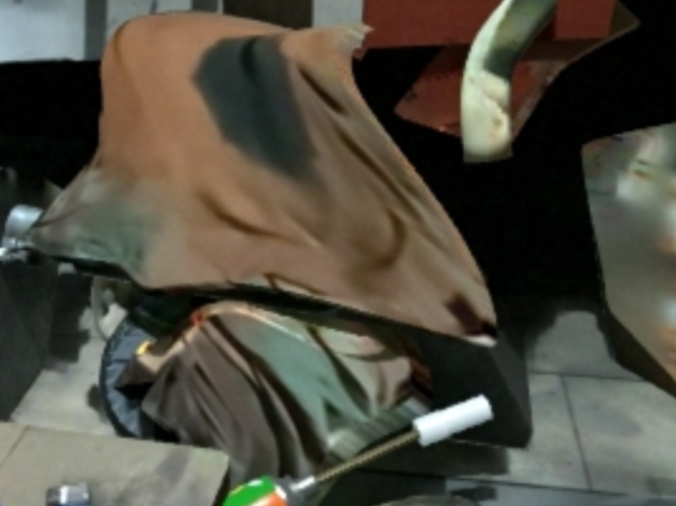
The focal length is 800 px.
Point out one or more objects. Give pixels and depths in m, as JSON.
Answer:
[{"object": "brown cloth", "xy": [201, 107], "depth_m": 0.597}]

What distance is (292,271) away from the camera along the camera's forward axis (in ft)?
1.932

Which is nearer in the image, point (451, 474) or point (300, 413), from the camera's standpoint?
point (300, 413)

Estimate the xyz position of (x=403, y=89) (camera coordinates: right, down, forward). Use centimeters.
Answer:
(10.4, -26.4, 133.1)

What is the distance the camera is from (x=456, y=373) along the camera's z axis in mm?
734

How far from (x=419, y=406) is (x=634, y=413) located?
0.304 metres

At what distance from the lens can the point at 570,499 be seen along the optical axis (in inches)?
28.59

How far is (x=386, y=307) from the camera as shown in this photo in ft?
1.984

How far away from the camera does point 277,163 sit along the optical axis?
592 mm

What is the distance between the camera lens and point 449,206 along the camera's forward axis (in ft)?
4.090

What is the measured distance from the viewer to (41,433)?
46.8cm

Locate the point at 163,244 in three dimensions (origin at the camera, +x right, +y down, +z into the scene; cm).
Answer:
(-13.5, -0.6, 60.5)

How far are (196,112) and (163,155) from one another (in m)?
0.044

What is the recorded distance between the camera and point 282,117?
576mm

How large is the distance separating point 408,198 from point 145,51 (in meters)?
0.229

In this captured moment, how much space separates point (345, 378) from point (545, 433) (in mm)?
277
